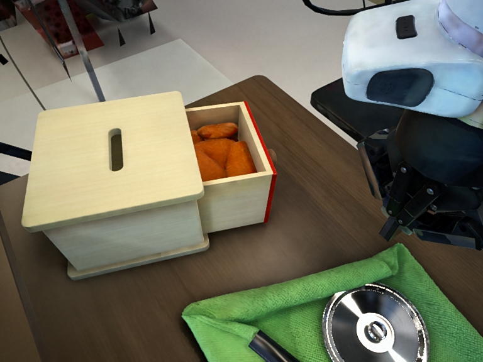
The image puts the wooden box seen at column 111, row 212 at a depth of 0.30 meters.
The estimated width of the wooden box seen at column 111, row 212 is 0.23 meters.
